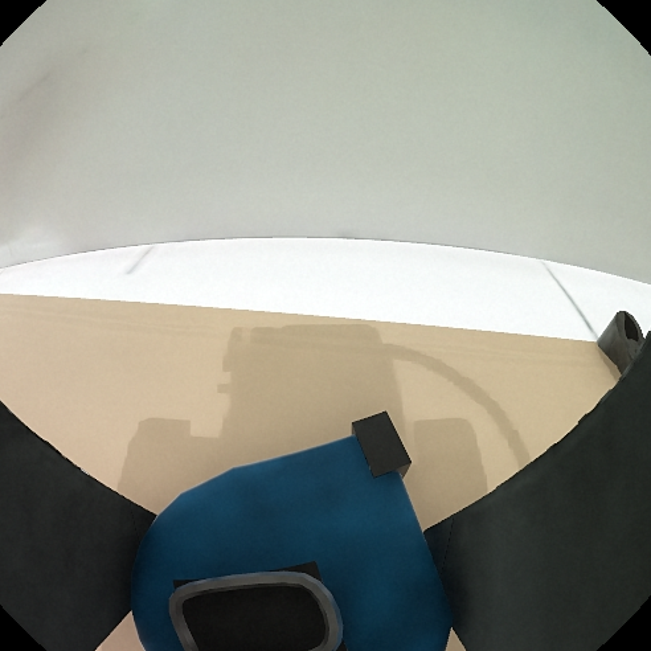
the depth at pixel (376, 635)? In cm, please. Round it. ~3 cm
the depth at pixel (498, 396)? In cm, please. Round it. ~10 cm
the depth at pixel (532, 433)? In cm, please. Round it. ~8 cm
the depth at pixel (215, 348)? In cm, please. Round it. ~12 cm
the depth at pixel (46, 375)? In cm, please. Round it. ~10 cm
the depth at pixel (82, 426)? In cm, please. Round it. ~8 cm
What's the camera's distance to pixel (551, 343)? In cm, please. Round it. ~11 cm
